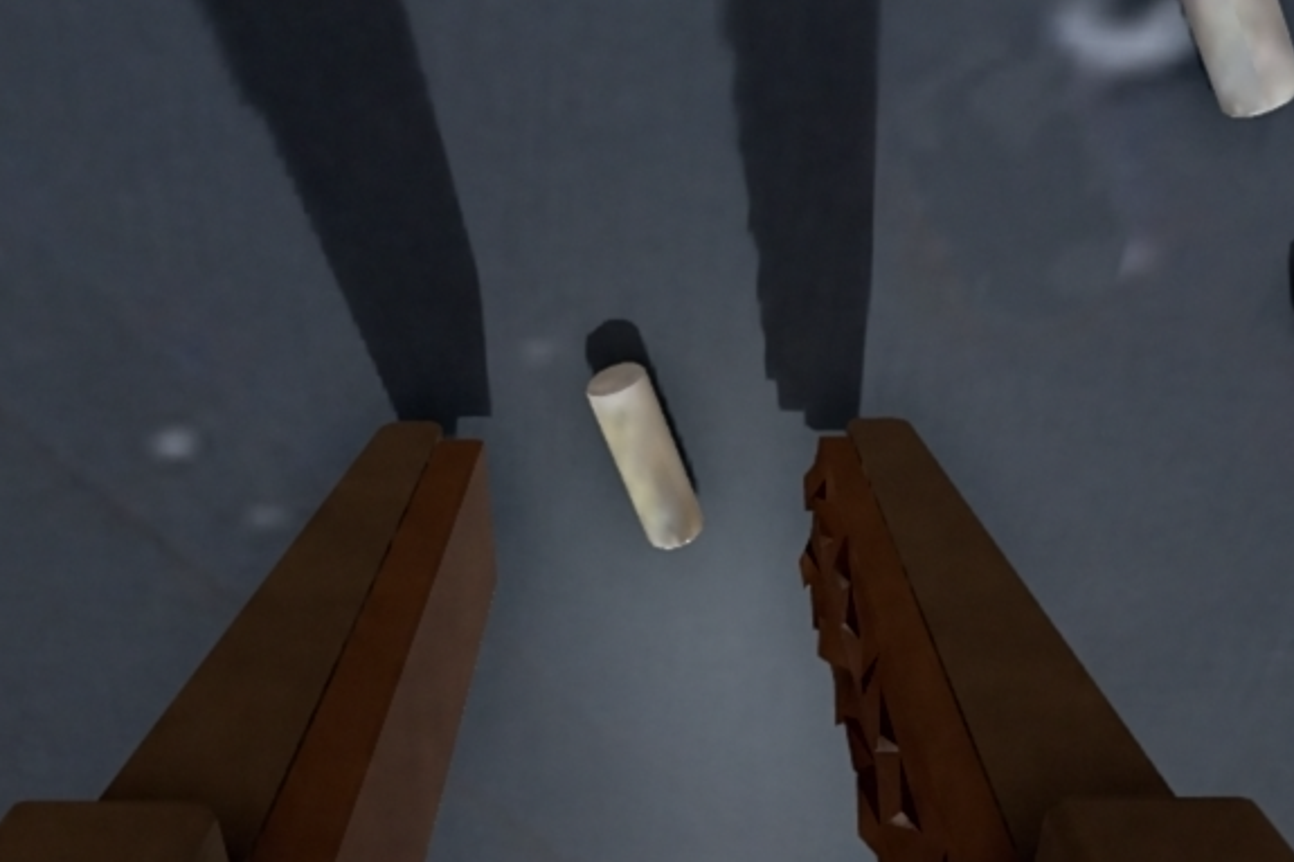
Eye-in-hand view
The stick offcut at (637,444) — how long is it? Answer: 16 millimetres.
